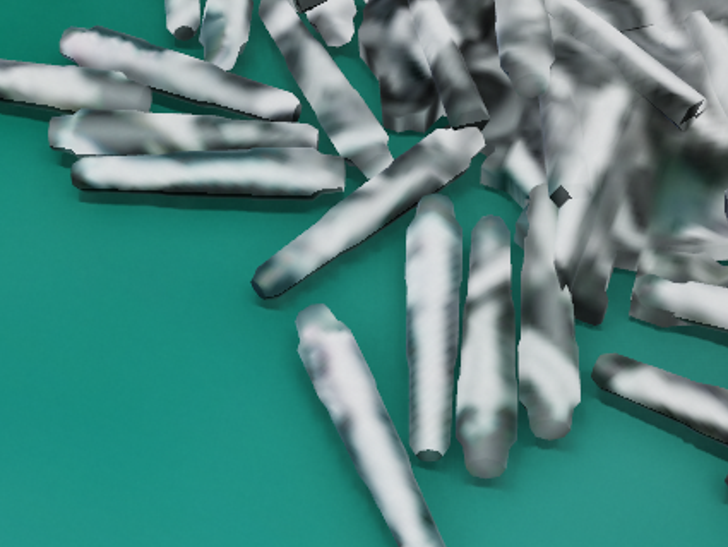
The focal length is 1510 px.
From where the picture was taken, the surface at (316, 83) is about 14.7 centimeters away.
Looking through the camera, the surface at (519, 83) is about 13.8 centimeters away.
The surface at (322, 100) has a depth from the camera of 14.6 centimeters.
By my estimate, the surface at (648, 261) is 13.4 centimeters from the camera.
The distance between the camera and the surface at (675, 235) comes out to 13.6 centimeters.
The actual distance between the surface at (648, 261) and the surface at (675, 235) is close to 0.5 centimeters.
